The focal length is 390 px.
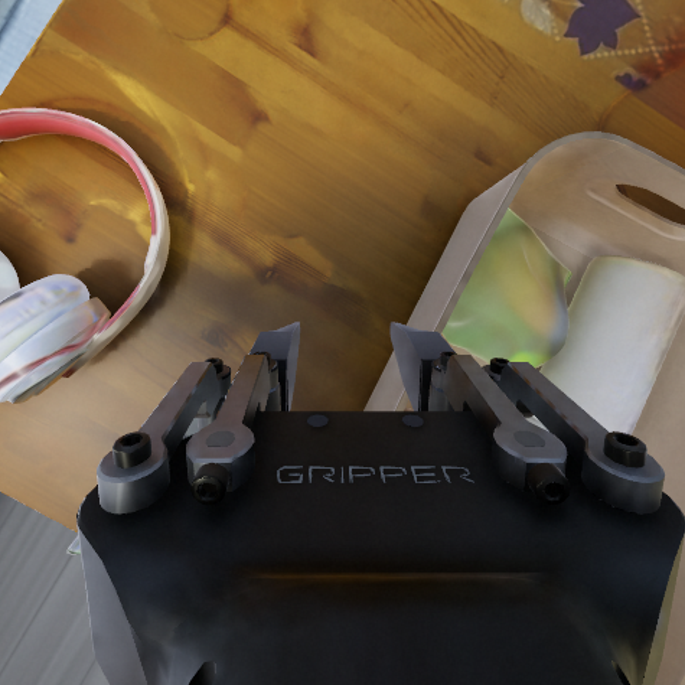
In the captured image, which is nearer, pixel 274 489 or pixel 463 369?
pixel 274 489

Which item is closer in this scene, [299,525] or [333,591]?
[333,591]

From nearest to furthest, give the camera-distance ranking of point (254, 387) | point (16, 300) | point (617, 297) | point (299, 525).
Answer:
point (299, 525), point (254, 387), point (16, 300), point (617, 297)

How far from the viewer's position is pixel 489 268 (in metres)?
0.259

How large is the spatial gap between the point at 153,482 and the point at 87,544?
0.011 meters

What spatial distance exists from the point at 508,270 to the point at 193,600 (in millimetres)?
251

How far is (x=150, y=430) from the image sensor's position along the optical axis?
0.235 ft

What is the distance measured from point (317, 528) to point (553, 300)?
262mm

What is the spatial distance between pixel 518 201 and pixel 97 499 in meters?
0.340

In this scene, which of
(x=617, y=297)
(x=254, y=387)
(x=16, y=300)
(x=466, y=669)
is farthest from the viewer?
(x=617, y=297)

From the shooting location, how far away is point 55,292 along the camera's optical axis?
0.804 ft

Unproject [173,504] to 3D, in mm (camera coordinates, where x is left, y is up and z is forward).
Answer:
(26, -23, 66)

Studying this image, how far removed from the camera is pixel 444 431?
0.085 m

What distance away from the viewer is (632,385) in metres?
0.283

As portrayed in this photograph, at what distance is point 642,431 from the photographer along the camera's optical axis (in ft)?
1.028

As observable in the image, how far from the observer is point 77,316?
251 mm

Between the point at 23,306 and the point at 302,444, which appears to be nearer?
the point at 302,444

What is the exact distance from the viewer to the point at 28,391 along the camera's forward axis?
0.810 feet

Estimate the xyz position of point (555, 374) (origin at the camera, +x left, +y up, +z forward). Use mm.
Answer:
(-156, -16, 305)

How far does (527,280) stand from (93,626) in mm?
260

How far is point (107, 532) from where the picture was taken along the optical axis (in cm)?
6.1

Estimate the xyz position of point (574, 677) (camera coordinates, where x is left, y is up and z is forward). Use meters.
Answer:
(-0.018, -0.025, 0.038)

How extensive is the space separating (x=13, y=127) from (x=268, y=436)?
331 mm
